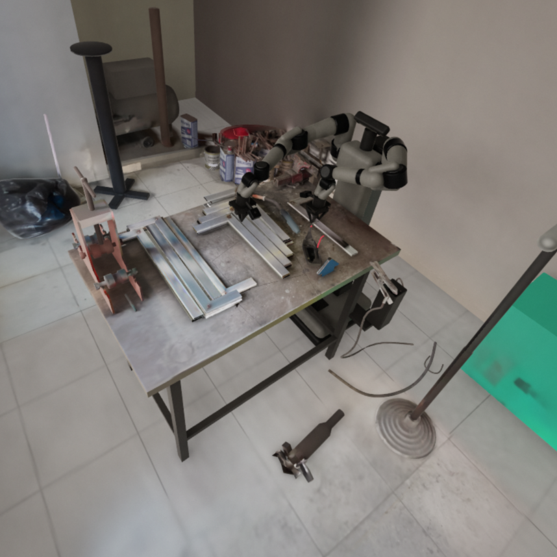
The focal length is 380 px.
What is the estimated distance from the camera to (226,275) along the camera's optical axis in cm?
151.4

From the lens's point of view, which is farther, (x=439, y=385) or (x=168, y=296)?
(x=439, y=385)

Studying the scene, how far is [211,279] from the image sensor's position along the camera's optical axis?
147.7 cm

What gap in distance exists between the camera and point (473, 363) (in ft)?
7.51

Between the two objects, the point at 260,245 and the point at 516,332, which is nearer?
the point at 260,245

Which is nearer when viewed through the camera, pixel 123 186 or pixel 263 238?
pixel 263 238

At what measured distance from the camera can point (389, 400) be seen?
2.24 meters

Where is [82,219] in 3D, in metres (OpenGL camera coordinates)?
(-0.631, 0.188, -1.190)

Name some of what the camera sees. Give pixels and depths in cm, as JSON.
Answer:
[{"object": "black garbage bag", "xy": [28, 203], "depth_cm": 264.0}, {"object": "black cross base stand", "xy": [119, 182], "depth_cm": 311.3}, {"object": "grey round base stand", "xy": [393, 416], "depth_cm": 214.0}]

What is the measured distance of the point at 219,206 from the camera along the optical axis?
1761 mm

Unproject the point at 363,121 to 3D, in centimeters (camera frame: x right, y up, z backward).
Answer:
(37.0, 68.4, -164.7)

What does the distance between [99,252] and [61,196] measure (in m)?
1.82

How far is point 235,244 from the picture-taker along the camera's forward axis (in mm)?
1645

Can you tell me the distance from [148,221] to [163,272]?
1.049 ft

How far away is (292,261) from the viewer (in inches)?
63.65

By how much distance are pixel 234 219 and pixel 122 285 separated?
0.57m

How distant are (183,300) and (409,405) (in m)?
1.52

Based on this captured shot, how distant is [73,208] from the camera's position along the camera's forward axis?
1223 mm
